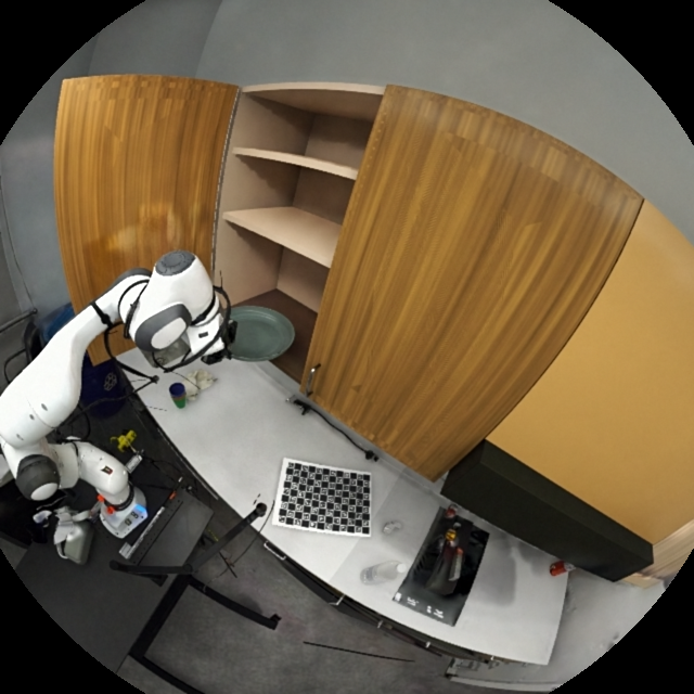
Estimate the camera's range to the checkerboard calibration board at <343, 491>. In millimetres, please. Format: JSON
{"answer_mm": 1028}
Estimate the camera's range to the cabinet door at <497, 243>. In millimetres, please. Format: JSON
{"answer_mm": 360}
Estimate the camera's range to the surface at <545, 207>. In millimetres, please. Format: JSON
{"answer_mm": 293}
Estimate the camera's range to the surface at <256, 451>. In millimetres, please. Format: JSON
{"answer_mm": 1079}
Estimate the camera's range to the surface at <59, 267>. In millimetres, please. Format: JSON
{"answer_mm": 1163}
